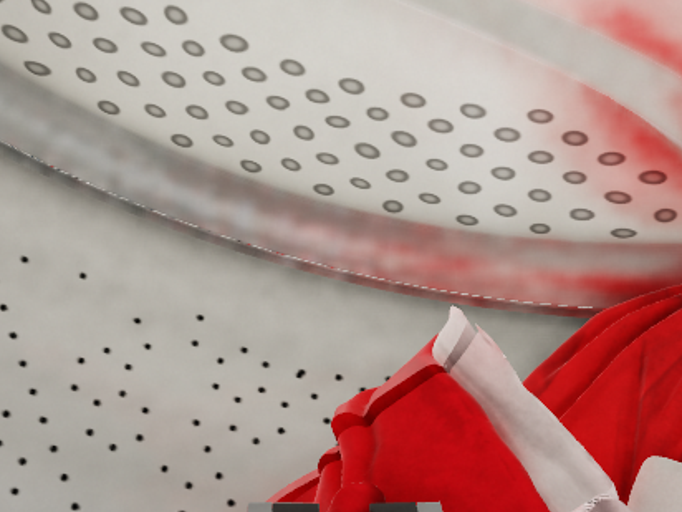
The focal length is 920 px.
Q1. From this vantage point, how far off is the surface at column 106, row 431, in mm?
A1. Around 318 mm.

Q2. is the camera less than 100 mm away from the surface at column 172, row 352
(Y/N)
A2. N

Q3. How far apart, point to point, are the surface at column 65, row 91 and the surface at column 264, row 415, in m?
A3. It comes to 0.134 m.

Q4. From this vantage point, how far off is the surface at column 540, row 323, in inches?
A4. It's about 13.7 in away.

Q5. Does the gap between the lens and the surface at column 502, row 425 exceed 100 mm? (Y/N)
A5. Y

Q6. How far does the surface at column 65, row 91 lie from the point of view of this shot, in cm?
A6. Looks like 31.9 cm.

